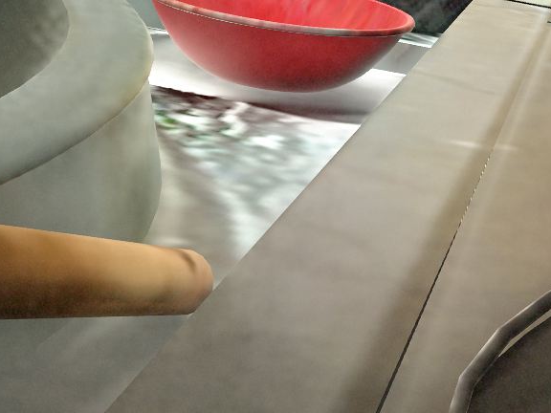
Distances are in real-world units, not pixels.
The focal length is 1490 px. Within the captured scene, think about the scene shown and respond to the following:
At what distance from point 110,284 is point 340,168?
11.0cm

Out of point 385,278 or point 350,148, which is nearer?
point 385,278

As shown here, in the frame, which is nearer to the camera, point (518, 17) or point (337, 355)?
point (337, 355)

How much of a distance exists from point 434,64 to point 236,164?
10.5 centimetres

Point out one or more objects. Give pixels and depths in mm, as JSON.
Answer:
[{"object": "small skimmer", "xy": [106, 276], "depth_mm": 383}]

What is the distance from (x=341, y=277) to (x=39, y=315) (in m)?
0.075

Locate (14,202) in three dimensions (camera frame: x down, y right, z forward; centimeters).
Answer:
(-0.1, -6.8, 38.5)

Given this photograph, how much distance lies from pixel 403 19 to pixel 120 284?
17.57 inches

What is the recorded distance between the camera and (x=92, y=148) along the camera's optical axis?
438 mm

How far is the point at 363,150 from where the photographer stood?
1.628 feet

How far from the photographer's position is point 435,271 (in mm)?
386

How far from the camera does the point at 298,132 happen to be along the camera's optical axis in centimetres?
69.7

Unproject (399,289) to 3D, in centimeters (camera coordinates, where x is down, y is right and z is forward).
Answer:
(2.1, 3.1, 36.9)

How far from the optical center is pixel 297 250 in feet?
1.264

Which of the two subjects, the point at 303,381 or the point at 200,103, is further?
the point at 200,103

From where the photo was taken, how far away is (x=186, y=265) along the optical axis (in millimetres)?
433

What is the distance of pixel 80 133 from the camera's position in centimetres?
42.1

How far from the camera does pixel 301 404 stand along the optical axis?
295 millimetres
